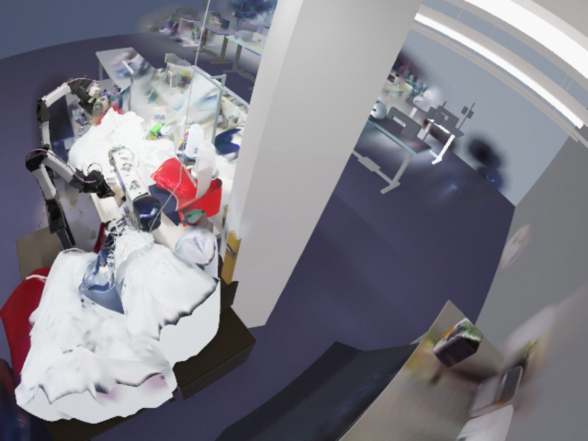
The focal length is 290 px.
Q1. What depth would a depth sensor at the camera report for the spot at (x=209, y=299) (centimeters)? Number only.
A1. 113.5

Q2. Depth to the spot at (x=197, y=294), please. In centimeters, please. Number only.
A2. 111.3

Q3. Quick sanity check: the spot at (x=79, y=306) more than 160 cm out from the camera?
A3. no

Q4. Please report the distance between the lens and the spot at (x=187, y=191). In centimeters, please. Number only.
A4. 144.5

